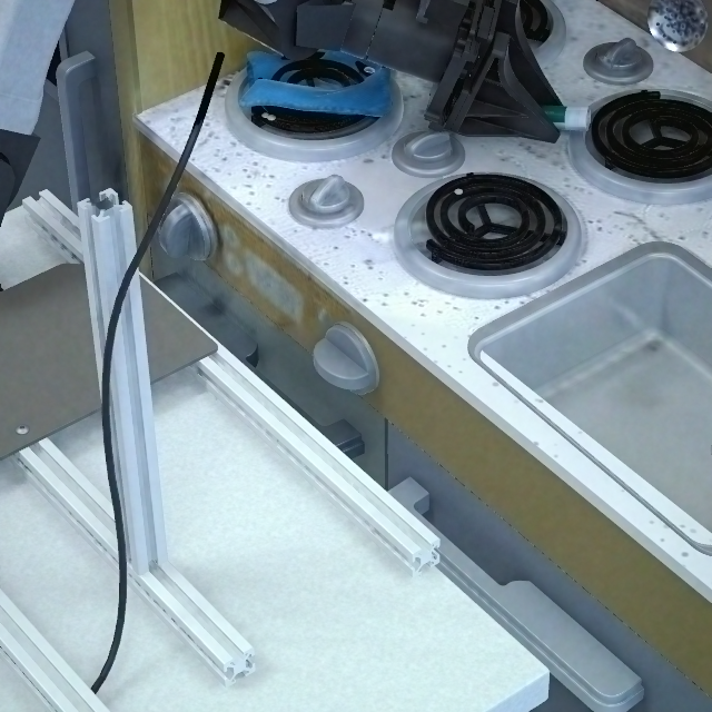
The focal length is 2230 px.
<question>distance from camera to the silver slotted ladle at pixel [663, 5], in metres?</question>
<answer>Roughly 1.67 meters</answer>
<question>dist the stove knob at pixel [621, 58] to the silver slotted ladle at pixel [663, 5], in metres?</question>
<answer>Roughly 0.07 meters</answer>
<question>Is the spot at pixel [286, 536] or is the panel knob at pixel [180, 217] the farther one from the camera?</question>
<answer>The panel knob at pixel [180, 217]</answer>
